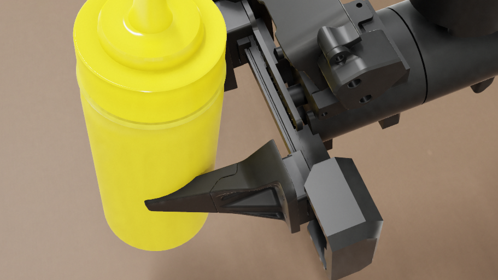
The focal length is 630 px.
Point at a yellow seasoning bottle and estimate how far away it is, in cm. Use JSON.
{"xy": [170, 146], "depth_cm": 27.2}
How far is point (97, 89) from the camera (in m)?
0.248
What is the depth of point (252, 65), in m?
0.347
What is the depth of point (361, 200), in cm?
27.7
